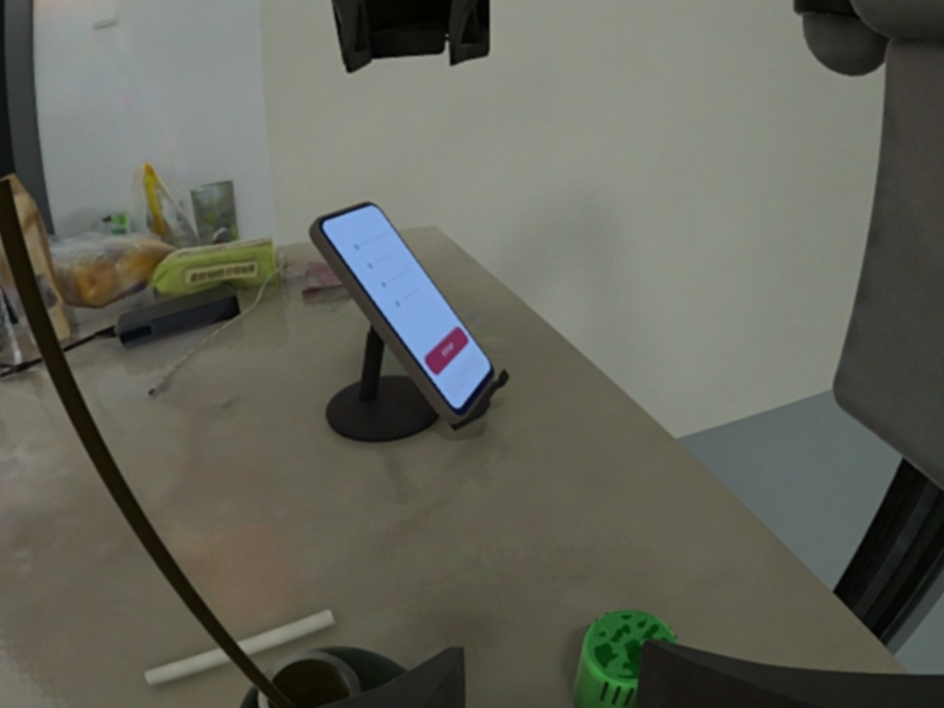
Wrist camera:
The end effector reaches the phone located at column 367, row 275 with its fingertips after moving 0.096 m left, 0.116 m up and 0.247 m forward.
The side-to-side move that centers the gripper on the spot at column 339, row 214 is 0.120 m left.
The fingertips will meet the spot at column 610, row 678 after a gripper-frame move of 0.030 m right, 0.055 m down and 0.075 m forward.
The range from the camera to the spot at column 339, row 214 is 0.331 m.
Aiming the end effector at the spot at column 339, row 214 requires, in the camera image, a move up.
